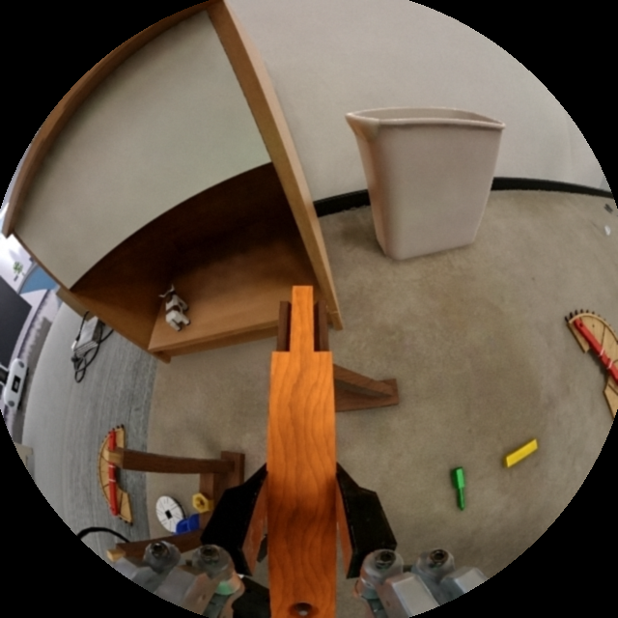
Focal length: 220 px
Q1. Measure the beige trash can near 435,190 to the white millstone near 166,512, straight line.
A1. My estimate is 72.0cm.

Q2. Need depth of the white millstone near 166,512 from the camera.
A2. Looks like 22.3cm.

Q3. how far apart the charger near 89,336 and the ox near 172,313
A3. roughly 69.9cm

Q4. Does the camera see the point at 500,168 from a shorter distance than the charger near 89,336?
A4. yes

Q5. Can you tell how far the orange wooden beam near 291,464 is from the camera?
A5. Close to 8.0cm.

Q6. Does the camera see the ox near 172,313 at a greater distance than the beige trash can near 435,190?
A6. yes

Q7. What is the distance between the camera and the point at 341,166?
A7. I'd estimate 46.7cm.

Q8. Measure the point at 78,362 to the orange wooden beam near 291,464, straight line.
A8. 117.5cm

